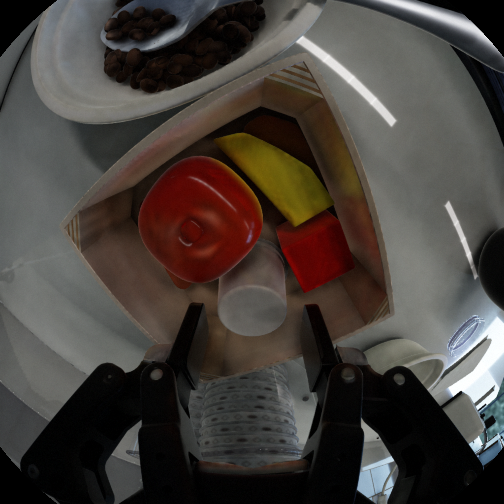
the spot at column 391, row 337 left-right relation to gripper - right
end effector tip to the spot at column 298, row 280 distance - 3 cm
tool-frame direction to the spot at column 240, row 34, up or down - up
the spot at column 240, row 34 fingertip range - 15 cm
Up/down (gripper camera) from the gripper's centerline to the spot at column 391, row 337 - down
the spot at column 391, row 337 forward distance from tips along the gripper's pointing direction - 5 cm
